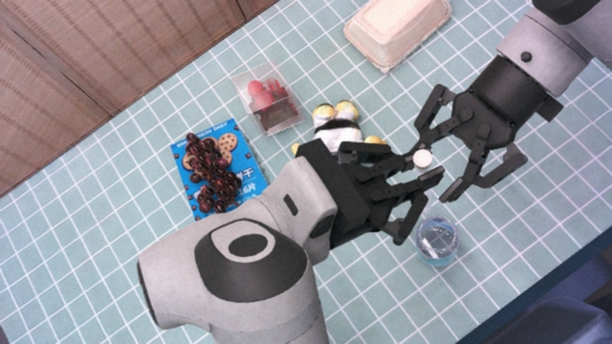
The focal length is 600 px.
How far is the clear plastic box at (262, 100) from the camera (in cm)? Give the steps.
Physical span: about 8.3 cm
Edges: (244, 110), (290, 87)
Span in pixels = sqrt((290 - 244)^2 + (110 - 87)^2) = 51 px
Distance = focal length * physical span / span in pixels = 600 * 8.3 / 51 = 97.6 cm
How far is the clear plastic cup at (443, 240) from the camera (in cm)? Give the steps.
Physical span: about 6.5 cm
Edges: (415, 240), (459, 240)
Span in pixels = 459 - 415 = 44 px
Distance = focal length * physical span / span in pixels = 600 * 6.5 / 44 = 88.6 cm
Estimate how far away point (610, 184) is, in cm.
94.0
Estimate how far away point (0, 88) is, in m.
1.388
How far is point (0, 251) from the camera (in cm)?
110.9
